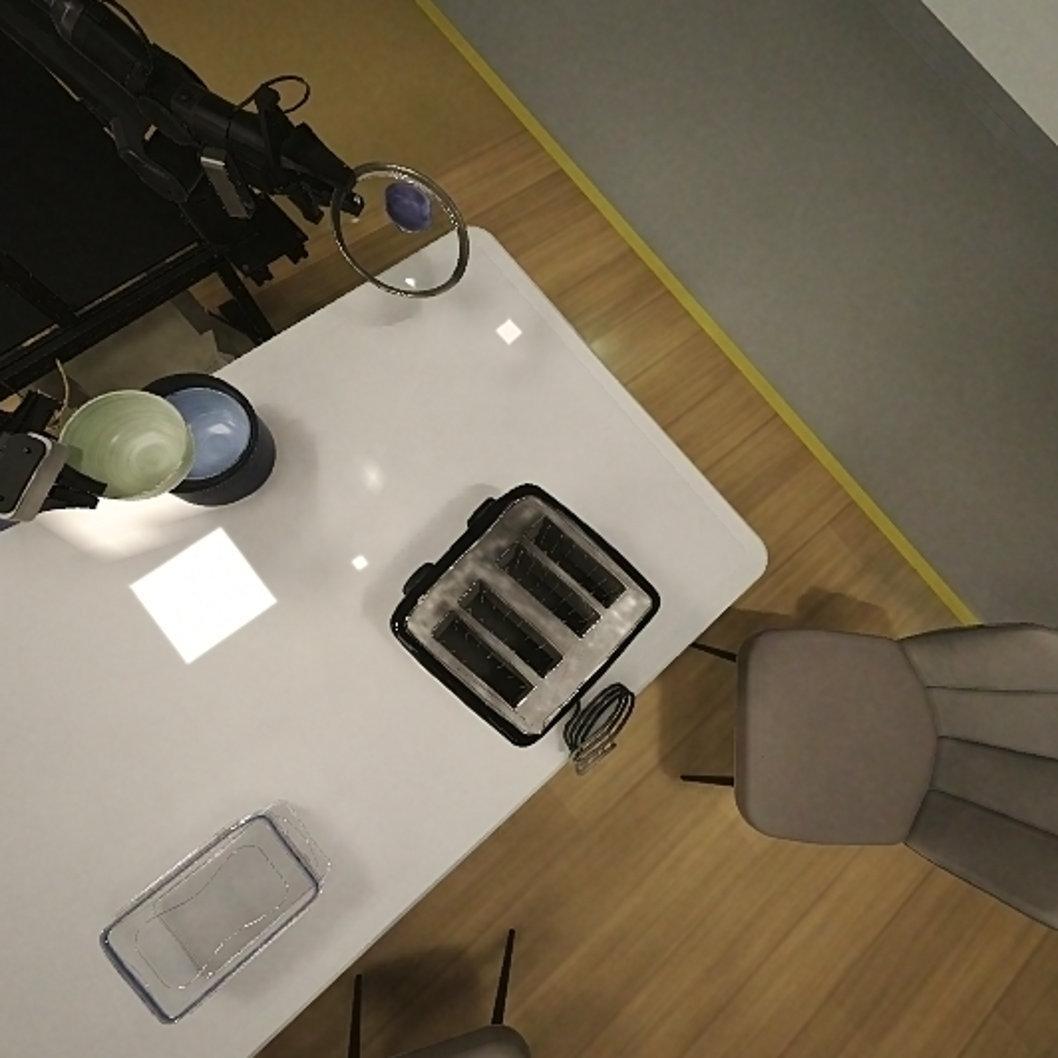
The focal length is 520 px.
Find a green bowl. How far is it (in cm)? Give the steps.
Pixel: (130, 442)
Opposite edges: (92, 400), (166, 491)
Apparent size = √((166 − 92)² + (491 − 400)²) = 117 px
Actual size ≈ 13.5 cm
Depth = focal length × actual size / apparent size = 520 × 13.5 / 117 = 60.0 cm
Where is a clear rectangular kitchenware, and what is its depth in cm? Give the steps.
Pixel: (235, 897)
Opposite edges: (177, 863), (254, 958)
Apparent size = √((254 − 177)² + (958 − 863)²) = 122 px
Actual size ≈ 13.7 cm
Depth = focal length × actual size / apparent size = 520 × 13.7 / 122 = 58.4 cm
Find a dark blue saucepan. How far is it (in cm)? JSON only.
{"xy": [245, 474], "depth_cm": 69.9}
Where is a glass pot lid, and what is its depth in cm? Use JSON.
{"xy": [390, 203], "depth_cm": 61.1}
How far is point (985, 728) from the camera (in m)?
1.042
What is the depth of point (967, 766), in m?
1.057
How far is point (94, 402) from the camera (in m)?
0.596
